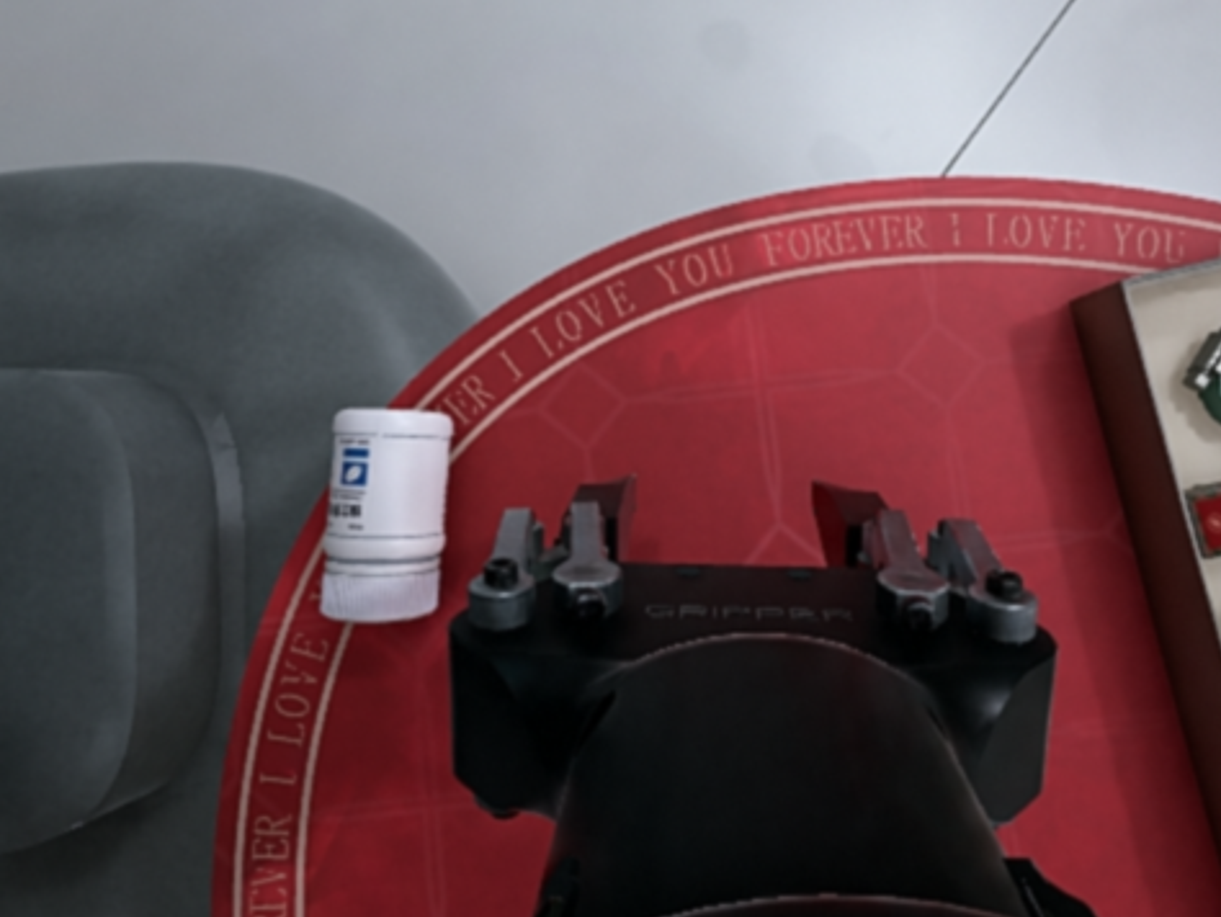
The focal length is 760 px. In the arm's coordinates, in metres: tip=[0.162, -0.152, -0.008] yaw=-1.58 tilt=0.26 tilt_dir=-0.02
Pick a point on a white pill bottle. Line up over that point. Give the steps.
White pill bottle: pixel (372, 531)
Going straight down, the gripper lands at: (715, 478)
Error right in the image ≈ -0.117 m
Error up in the image ≈ -0.019 m
Image right, in the arm's axes = (cos(yaw), sin(yaw)) = (cos(-1.58), sin(-1.58)) = (-0.009, -1.000)
Image up, in the arm's axes = (-sin(yaw), cos(yaw)) = (1.000, -0.009)
Move = error right · image right + error up · image up = -0.117 · (-0.009, -1.000) + (-0.019) · (1.000, -0.009) = (-0.018, 0.117) m
Goal = tip + move = (0.162, -0.152) + (-0.018, 0.117) = (0.144, -0.035) m
Length of the move = √((-0.018)² + 0.117²) = 0.118 m
Lined up before the move (within 0.02 m)? 0.118 ≥ 0.02, so no
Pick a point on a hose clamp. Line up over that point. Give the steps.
Hose clamp: pixel (1209, 392)
Going straight down, the gripper lands at: (715, 478)
Error right in the image ≈ 0.186 m
Error up in the image ≈ 0.037 m
Image right, in the arm's axes = (cos(yaw), sin(yaw)) = (cos(-1.58), sin(-1.58)) = (-0.009, -1.000)
Image up, in the arm's axes = (-sin(yaw), cos(yaw)) = (1.000, -0.009)
Move = error right · image right + error up · image up = 0.186 · (-0.009, -1.000) + 0.037 · (1.000, -0.009) = (0.035, -0.186) m
Goal = tip + move = (0.162, -0.152) + (0.035, -0.186) = (0.197, -0.338) m
Length of the move = √(0.035² + (-0.186)²) = 0.189 m
Lined up before the move (within 0.02 m)? 0.189 ≥ 0.02, so no
